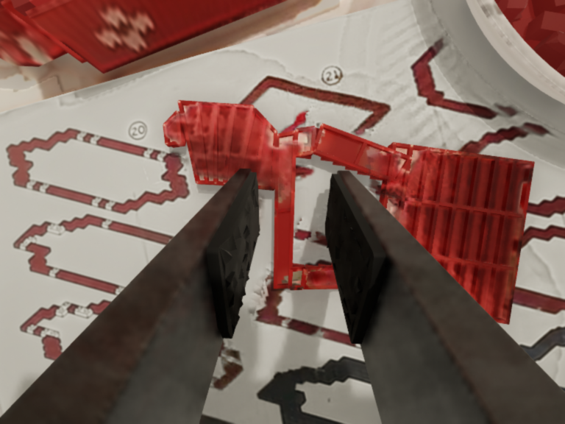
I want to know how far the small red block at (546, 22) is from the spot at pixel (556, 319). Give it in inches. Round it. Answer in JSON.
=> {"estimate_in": 4}
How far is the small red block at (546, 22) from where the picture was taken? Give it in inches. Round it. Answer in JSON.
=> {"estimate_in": 3}
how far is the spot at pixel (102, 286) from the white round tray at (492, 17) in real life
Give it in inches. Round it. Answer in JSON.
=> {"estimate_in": 6}
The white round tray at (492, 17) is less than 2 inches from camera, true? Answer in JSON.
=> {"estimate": false}
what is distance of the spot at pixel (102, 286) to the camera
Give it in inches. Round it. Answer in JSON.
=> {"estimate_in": 3}
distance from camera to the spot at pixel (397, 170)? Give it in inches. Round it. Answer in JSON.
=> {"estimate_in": 3}
